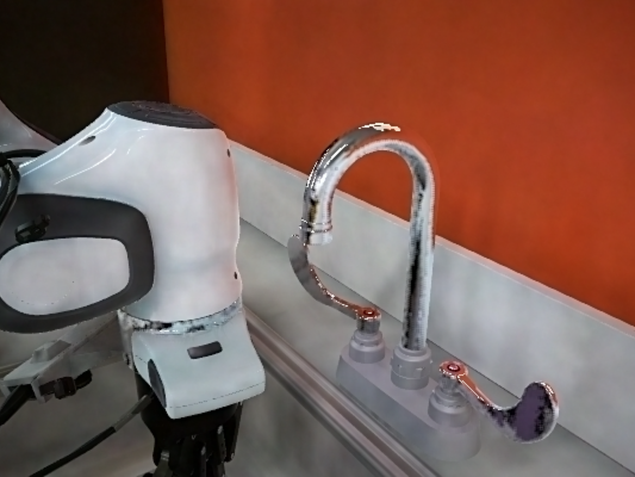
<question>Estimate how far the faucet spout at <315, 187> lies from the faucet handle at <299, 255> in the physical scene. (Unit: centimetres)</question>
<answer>18.3</answer>
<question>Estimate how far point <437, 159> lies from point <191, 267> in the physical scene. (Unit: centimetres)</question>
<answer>28.2</answer>
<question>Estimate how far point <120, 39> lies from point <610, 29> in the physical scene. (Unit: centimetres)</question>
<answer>82.9</answer>
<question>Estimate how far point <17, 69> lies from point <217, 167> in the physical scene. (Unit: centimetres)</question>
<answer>73.0</answer>
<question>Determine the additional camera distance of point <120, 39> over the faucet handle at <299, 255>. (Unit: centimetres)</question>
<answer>45.4</answer>
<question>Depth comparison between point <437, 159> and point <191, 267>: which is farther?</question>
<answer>point <437, 159></answer>
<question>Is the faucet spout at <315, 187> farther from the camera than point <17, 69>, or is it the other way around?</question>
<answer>point <17, 69></answer>
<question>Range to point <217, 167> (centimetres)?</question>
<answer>39.4</answer>
